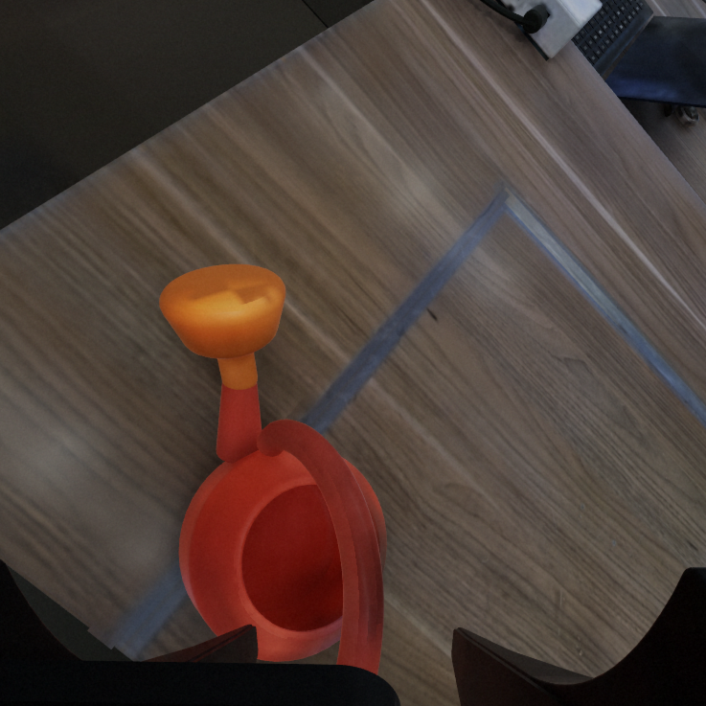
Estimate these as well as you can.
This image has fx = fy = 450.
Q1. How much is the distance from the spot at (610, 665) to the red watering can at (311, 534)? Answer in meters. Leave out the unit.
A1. 0.281

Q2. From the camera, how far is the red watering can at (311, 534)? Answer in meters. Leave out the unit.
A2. 0.290

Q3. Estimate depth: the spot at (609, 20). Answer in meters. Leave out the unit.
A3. 0.698

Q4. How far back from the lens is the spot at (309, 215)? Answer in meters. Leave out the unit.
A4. 0.351

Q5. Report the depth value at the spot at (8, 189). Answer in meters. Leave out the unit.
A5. 1.063

